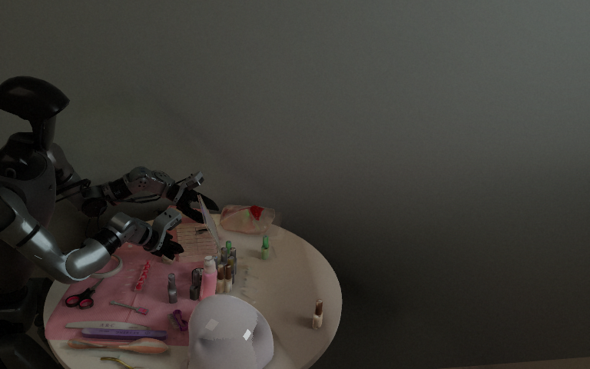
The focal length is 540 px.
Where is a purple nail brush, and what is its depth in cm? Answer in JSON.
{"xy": [173, 322], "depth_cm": 119.5}
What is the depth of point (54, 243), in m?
1.093
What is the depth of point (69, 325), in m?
1.183
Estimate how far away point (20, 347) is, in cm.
122.8
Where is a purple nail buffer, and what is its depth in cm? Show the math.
Location: (117, 334)
Opposite edges: (81, 332), (168, 336)
Span in pixels = √((168 - 81)² + (336 - 332)²) = 87 px
Physical span ≈ 18.4 cm
Distance = focal length · physical span / span in pixels = 540 · 18.4 / 87 = 114.2 cm
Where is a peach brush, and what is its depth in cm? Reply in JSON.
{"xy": [149, 344], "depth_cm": 111.4}
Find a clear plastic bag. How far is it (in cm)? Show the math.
Location: (259, 218)
Opposite edges: (219, 219), (281, 222)
Span in pixels = √((281 - 219)² + (222 - 219)²) = 62 px
Physical span ≈ 18.5 cm
Distance = focal length · physical span / span in pixels = 540 · 18.5 / 62 = 161.1 cm
